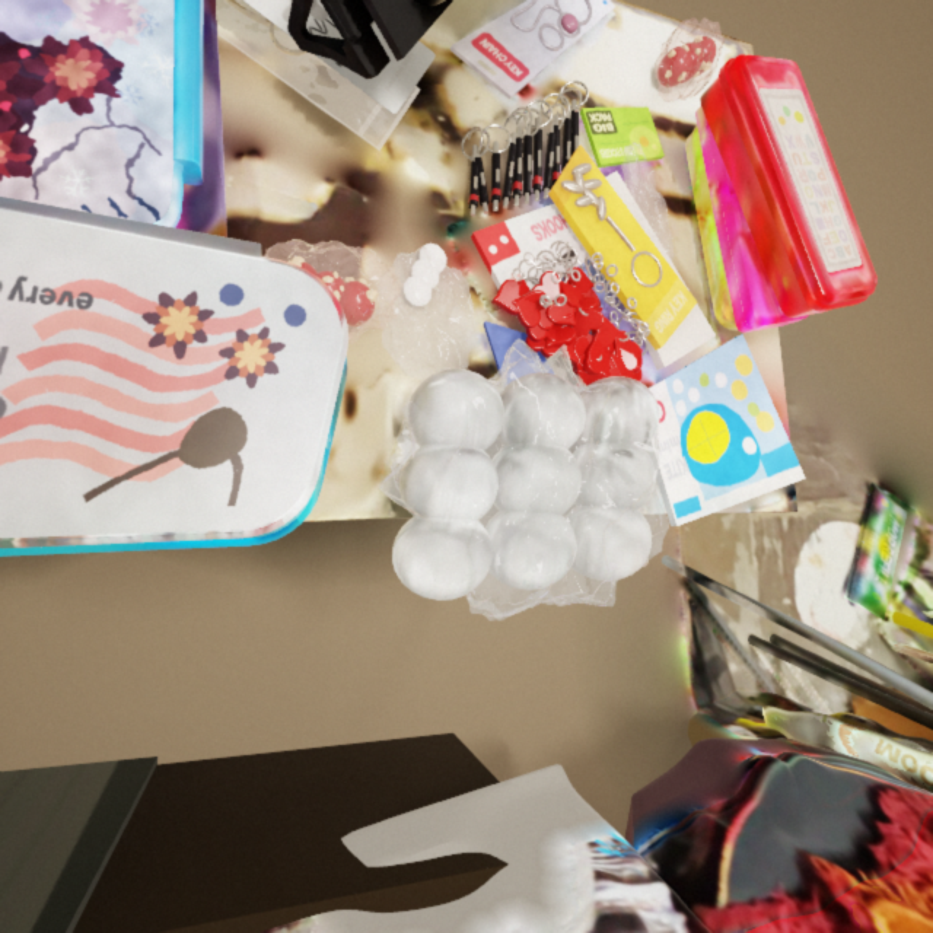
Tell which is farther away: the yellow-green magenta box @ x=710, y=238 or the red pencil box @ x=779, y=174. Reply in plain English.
The yellow-green magenta box is farther.

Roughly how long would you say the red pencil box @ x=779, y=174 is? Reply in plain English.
Around 8in, longest side.

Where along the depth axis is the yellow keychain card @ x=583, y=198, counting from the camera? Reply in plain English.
Approximately 18in.

